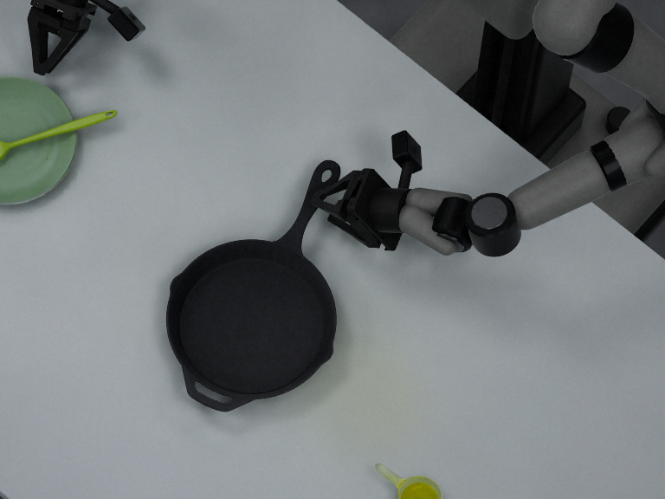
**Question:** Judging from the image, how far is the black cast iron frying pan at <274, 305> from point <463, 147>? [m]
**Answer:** 0.33 meters

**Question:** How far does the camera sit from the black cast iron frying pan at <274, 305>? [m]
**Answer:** 4.35 meters

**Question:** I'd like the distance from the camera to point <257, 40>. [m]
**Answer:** 4.49 meters

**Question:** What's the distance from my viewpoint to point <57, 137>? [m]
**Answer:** 4.43 meters

